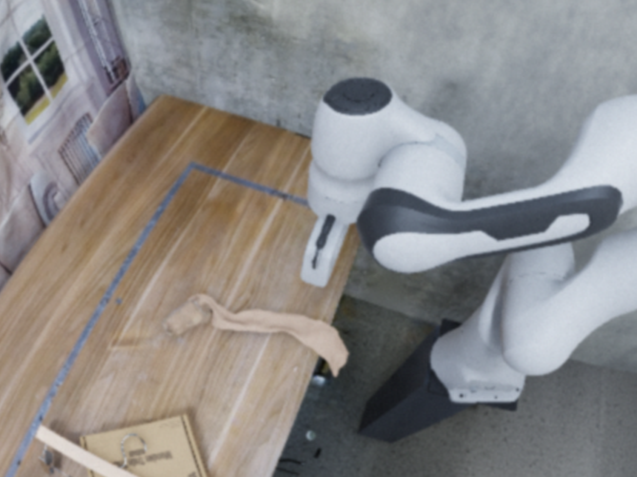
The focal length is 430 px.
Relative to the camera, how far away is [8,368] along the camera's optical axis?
75.9 centimetres

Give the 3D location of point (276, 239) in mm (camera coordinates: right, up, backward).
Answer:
(-99, -2, -1014)

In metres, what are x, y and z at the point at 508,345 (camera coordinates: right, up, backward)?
(0.255, -0.152, -0.542)

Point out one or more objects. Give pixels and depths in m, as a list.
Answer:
- beige wrap (268, 322): 0.898 m
- brown cardboard package (177, 473): 0.659 m

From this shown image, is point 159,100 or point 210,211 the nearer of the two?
point 210,211

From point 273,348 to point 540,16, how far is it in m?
0.870

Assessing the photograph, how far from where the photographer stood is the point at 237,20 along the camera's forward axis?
96.5 centimetres

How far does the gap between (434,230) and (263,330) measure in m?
0.583

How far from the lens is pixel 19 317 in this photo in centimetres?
82.4

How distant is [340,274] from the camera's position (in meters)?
0.978

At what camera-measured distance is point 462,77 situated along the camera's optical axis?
2.934 ft

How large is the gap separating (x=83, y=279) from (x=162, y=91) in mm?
668

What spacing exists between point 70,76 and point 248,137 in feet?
1.706

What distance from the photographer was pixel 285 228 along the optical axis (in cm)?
103.2

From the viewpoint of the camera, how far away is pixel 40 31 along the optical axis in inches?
29.21

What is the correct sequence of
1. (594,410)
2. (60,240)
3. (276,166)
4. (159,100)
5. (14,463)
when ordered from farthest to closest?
(594,410) > (159,100) > (276,166) > (60,240) > (14,463)

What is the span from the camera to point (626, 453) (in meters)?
1.493

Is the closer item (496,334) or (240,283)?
(496,334)
